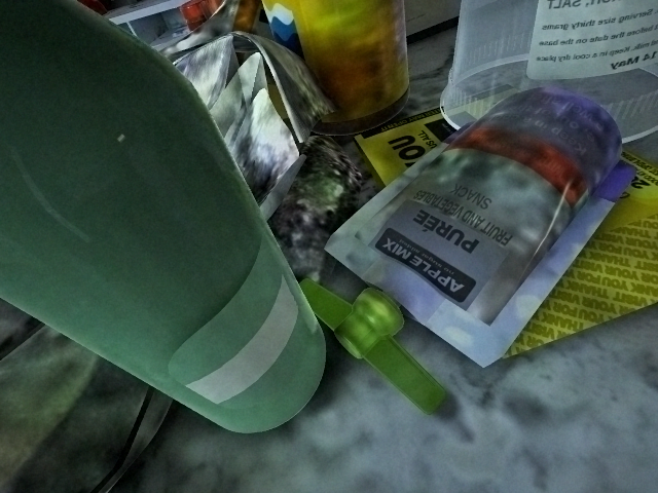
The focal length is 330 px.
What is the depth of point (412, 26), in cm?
28.8
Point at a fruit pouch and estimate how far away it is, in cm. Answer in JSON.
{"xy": [508, 197], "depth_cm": 11.9}
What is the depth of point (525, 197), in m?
0.117
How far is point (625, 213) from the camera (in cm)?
12.8
